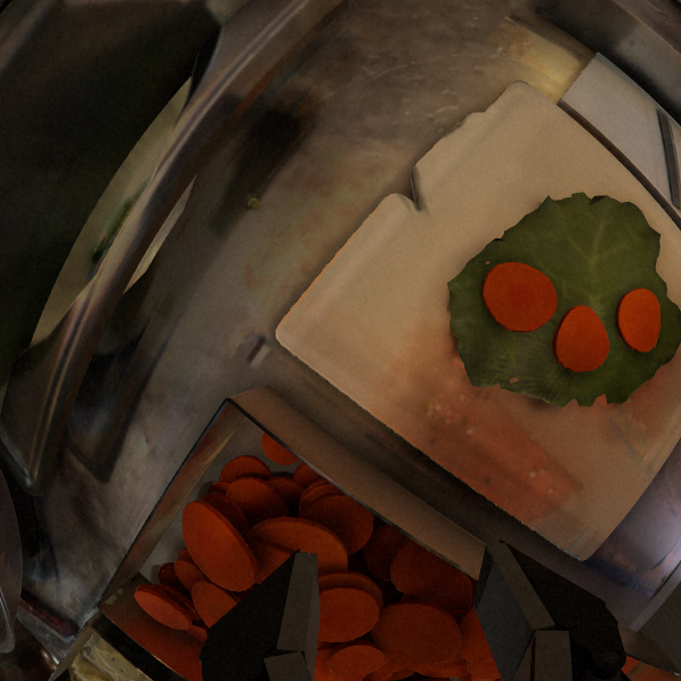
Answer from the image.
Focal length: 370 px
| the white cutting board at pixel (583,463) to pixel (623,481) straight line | 0.033 m. |
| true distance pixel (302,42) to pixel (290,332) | 0.123 m. |
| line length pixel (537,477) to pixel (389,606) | 0.095 m. |
